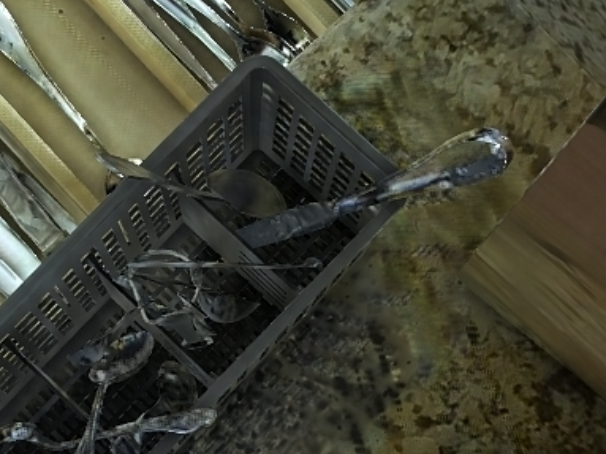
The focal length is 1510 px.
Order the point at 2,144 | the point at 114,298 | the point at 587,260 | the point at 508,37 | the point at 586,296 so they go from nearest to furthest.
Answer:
the point at 587,260 < the point at 586,296 < the point at 114,298 < the point at 508,37 < the point at 2,144

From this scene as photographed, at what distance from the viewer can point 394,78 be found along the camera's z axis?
840 millimetres

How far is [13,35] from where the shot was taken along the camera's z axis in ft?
3.10

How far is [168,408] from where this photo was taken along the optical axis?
75.0 centimetres

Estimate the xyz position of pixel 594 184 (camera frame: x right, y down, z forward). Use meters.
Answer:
(0.104, -0.015, 0.547)

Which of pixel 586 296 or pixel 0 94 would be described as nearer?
pixel 586 296

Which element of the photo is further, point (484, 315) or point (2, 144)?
point (2, 144)

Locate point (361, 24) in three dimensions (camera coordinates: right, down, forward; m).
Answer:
(0.032, -0.112, 0.846)

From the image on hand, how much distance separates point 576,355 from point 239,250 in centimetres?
17.9

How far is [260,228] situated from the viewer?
2.524 feet

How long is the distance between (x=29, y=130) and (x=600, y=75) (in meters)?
0.34

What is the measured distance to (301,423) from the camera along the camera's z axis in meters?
0.80

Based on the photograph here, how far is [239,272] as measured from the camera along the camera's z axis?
2.658 feet

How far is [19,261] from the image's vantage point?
0.92 metres

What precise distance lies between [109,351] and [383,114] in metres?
0.20

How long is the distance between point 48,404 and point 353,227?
0.19 meters

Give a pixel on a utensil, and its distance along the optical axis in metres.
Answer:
[227,309], 0.765 metres

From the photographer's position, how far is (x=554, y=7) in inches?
32.03
